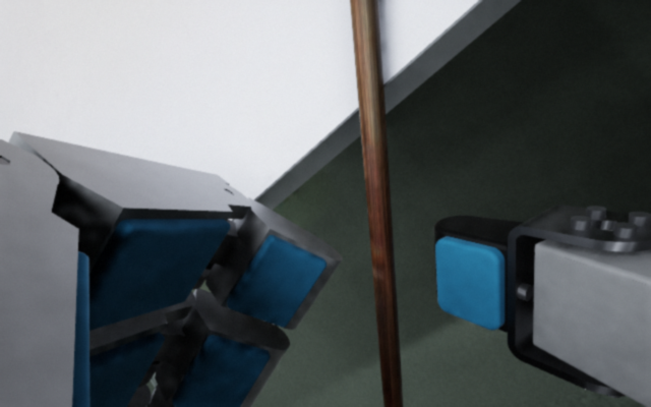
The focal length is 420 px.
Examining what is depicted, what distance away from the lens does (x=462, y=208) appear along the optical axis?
76.4 cm

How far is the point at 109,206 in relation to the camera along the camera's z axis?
6.4 cm

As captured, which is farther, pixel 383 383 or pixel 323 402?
pixel 323 402

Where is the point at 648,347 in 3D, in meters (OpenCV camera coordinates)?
(0.059, 0.026, 0.077)

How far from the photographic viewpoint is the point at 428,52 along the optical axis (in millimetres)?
107

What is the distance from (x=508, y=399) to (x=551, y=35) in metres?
0.644

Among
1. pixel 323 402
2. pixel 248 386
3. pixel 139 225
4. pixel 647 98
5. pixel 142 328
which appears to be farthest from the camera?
pixel 323 402

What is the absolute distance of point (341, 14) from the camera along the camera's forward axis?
0.112 meters

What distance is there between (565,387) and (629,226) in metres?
0.818

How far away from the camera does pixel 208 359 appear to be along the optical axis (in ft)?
0.357

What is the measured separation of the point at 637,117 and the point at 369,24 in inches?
27.53

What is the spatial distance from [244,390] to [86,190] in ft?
0.250

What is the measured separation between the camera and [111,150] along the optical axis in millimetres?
161

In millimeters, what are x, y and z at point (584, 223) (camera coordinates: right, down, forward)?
(54, 4, 87)

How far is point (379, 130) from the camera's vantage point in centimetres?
10.7

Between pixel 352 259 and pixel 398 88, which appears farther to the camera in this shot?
pixel 352 259

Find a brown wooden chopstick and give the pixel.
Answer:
(379, 191)

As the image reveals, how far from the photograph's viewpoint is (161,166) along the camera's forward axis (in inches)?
3.74
